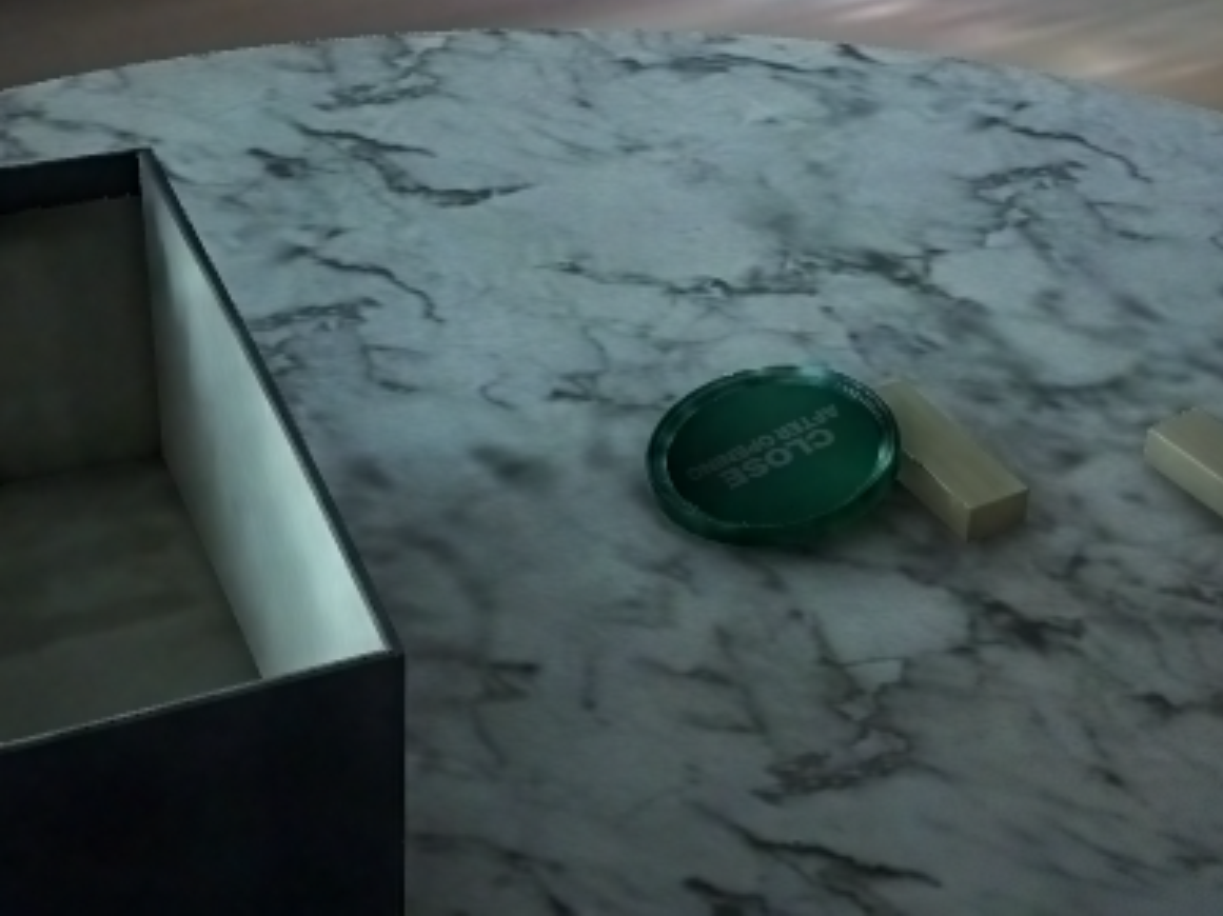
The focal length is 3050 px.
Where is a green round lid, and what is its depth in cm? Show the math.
Location: (829, 415)
Endpoints: (644, 456), (900, 456)
Span in pixels = 900 − 644 = 256 px
Physical span ≈ 8.7 cm
Depth = focal length × physical span / span in pixels = 3050 × 8.7 / 256 = 103.7 cm
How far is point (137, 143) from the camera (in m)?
1.20
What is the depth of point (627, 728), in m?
0.93
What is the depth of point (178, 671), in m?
0.93
